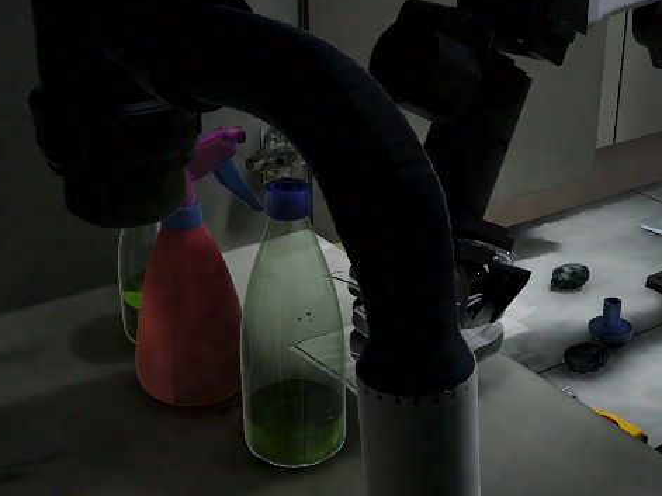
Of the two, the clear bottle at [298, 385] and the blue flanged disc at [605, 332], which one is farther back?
blue flanged disc
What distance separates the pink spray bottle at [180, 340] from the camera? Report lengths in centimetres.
79.5
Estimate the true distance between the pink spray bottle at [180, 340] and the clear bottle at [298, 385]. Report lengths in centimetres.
11.4
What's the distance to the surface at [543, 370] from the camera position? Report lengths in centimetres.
109.0
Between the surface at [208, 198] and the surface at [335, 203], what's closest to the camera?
surface at [335, 203]
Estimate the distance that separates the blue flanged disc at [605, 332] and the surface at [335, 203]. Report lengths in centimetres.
75.8
